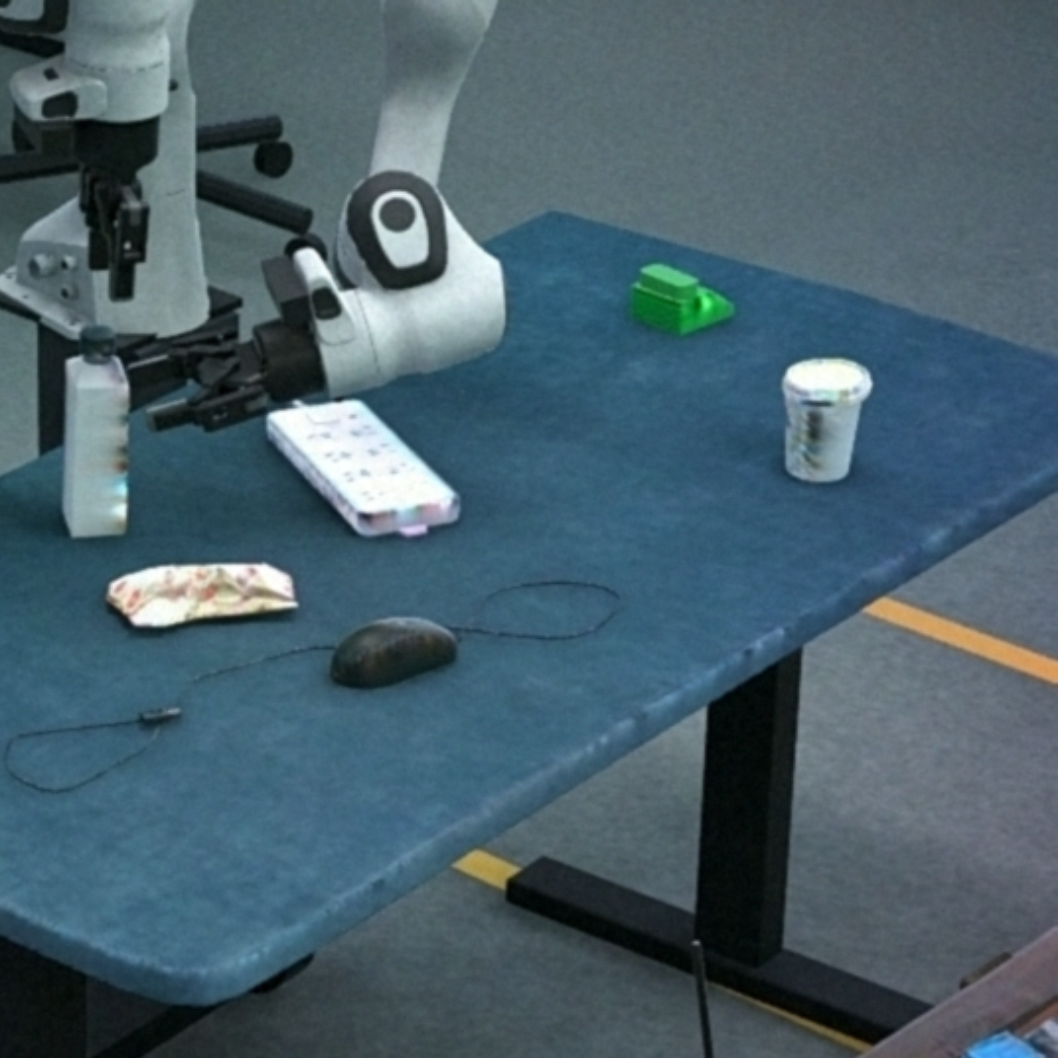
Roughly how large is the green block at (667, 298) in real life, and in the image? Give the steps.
True span ~ 9.7 cm
Opposite edges: (632, 285), (724, 319)
Apparent span = sqrt((724 - 632)**2 + (319 - 285)**2) = 98 px
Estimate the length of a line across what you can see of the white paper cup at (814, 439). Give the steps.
True span ~ 6.1 cm
Opposite edges: (785, 437), (852, 442)
Apparent span = sqrt((852 - 785)**2 + (442 - 437)**2) = 67 px
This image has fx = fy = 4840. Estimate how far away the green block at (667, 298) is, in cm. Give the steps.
Depth = focal length * true span / apparent span = 4840 * 9.7 / 98 = 479.1 cm
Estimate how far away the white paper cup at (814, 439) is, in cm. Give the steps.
Depth = focal length * true span / apparent span = 4840 * 6.1 / 67 = 440.7 cm
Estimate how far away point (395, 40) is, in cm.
432.7
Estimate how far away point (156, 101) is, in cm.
408.7
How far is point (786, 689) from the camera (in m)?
4.80
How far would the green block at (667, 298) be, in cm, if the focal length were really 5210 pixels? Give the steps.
Depth = focal length * true span / apparent span = 5210 * 9.7 / 98 = 515.7 cm
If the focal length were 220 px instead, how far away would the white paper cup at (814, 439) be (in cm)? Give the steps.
Depth = focal length * true span / apparent span = 220 * 6.1 / 67 = 20.0 cm
